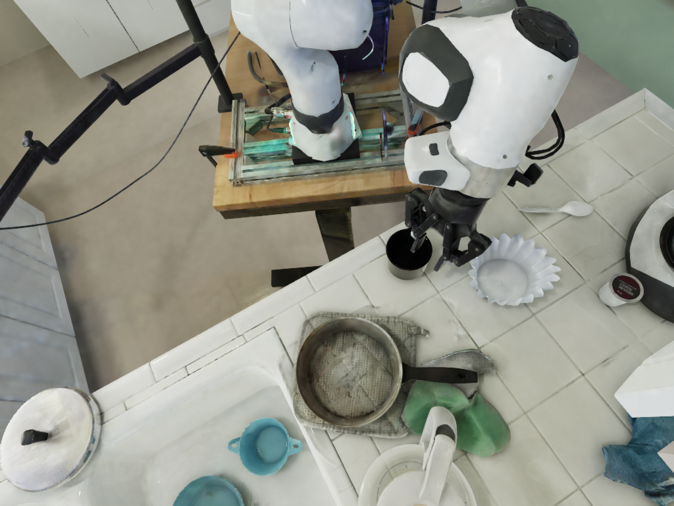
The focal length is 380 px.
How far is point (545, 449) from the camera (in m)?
0.56
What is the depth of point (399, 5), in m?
1.25
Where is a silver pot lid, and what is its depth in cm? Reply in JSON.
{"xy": [41, 430], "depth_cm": 61.4}
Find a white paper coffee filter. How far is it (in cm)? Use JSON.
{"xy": [517, 267], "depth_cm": 67.7}
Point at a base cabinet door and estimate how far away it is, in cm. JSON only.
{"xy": [32, 287], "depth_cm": 148.7}
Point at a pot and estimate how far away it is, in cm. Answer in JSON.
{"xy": [453, 374], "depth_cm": 56.2}
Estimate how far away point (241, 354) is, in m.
0.66
